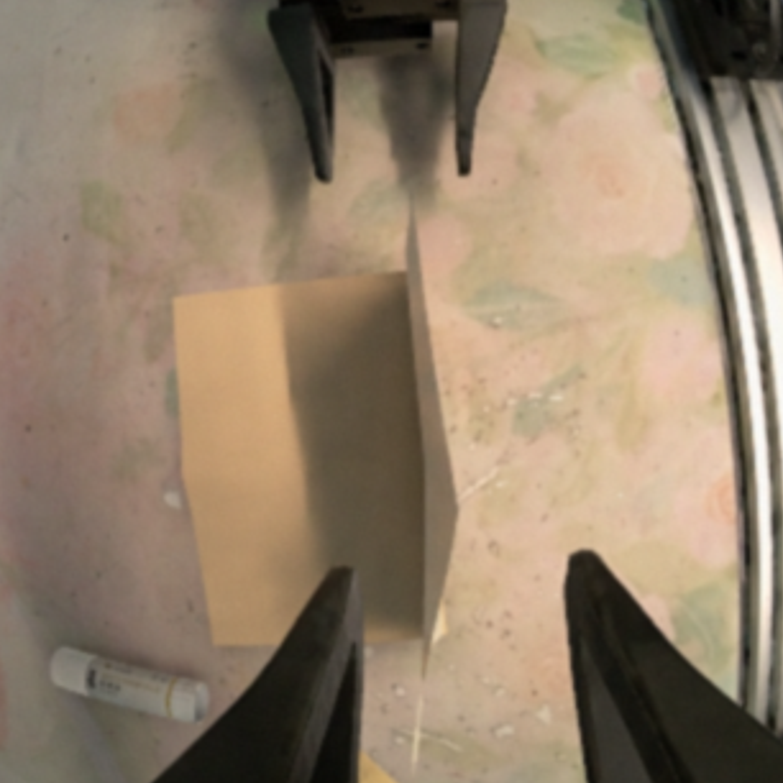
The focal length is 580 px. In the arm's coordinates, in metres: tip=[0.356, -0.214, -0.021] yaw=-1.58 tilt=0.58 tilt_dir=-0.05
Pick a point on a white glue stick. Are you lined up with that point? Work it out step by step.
White glue stick: pixel (190, 699)
Spot straight below the gripper: (452, 501)
Error right in the image ≈ -0.143 m
Error up in the image ≈ -0.129 m
Image right, in the arm's axes = (cos(yaw), sin(yaw)) = (cos(-1.58), sin(-1.58)) = (-0.009, -1.000)
Image up, in the arm's axes = (-sin(yaw), cos(yaw)) = (1.000, -0.009)
Move = error right · image right + error up · image up = -0.143 · (-0.009, -1.000) + (-0.129) · (1.000, -0.009) = (-0.128, 0.144) m
Goal = tip + move = (0.356, -0.214) + (-0.128, 0.144) = (0.228, -0.070) m
Length of the move = √((-0.128)² + 0.144²) = 0.193 m
Lined up (within 0.02 m)? 0.193 ≥ 0.02, so no
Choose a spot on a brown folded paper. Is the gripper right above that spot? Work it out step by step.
Brown folded paper: pixel (303, 387)
Spot straight below the gripper: (452, 501)
Error right in the image ≈ -0.068 m
Error up in the image ≈ 0.036 m
Image right, in the arm's axes = (cos(yaw), sin(yaw)) = (cos(-1.58), sin(-1.58)) = (-0.009, -1.000)
Image up, in the arm's axes = (-sin(yaw), cos(yaw)) = (1.000, -0.009)
Move = error right · image right + error up · image up = -0.068 · (-0.009, -1.000) + 0.036 · (1.000, -0.009) = (0.037, 0.068) m
Goal = tip + move = (0.356, -0.214) + (0.037, 0.068) = (0.393, -0.146) m
Length of the move = √(0.037² + 0.068²) = 0.077 m
Lined up (within 0.02 m)? 0.077 ≥ 0.02, so no
